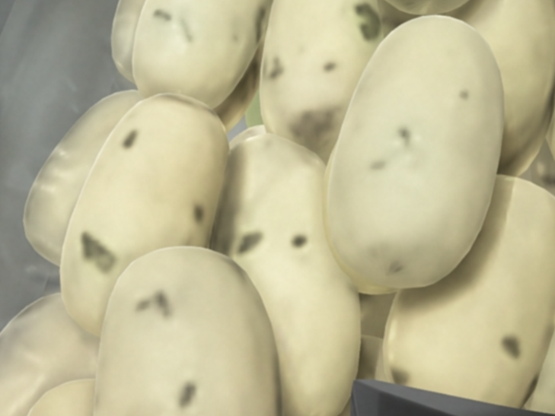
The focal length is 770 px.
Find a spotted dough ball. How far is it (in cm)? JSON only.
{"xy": [203, 353], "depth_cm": 12.1}
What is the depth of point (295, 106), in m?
0.17
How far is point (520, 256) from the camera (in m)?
0.15
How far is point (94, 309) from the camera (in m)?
0.15
